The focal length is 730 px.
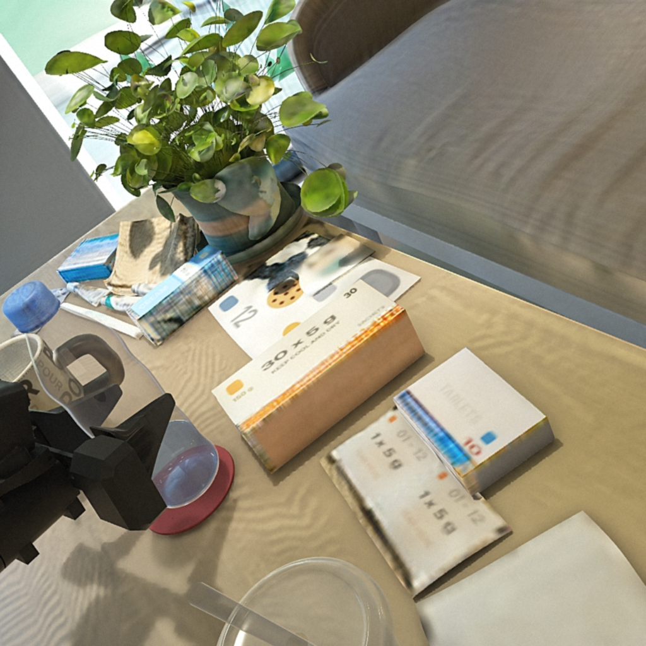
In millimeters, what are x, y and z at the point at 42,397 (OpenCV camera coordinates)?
(-248, 66, 643)

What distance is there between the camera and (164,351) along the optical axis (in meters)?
0.81

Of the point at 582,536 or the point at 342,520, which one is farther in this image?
the point at 342,520

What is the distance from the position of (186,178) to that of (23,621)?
1.587ft

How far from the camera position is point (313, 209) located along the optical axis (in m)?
0.73

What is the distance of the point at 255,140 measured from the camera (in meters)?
0.80

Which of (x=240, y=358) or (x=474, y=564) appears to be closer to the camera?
(x=474, y=564)

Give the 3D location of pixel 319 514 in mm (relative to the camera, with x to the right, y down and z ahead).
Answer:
(-3, 142, 539)

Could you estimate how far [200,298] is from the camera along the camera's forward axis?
0.83m

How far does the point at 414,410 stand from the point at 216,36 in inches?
18.62

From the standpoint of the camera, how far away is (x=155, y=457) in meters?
0.53

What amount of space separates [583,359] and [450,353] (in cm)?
11.0

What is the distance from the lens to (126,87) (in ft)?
2.83

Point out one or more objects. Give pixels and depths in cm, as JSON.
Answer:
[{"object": "clear drinking straw", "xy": [200, 590], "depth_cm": 29.0}, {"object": "green potted plant", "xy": [221, 182], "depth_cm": 79.3}, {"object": "white flat packet", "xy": [380, 456], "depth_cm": 54.3}, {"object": "white box", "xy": [502, 434], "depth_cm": 48.7}, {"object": "white carton", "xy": [270, 417], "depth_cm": 56.7}, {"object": "clear water bottle", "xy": [75, 378], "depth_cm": 50.0}]

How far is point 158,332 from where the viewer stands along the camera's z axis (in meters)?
0.82

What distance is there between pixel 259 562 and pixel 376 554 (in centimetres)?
9.4

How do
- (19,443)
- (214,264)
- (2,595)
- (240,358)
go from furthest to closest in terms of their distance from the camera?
1. (214,264)
2. (240,358)
3. (2,595)
4. (19,443)

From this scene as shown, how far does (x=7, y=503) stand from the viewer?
469 mm
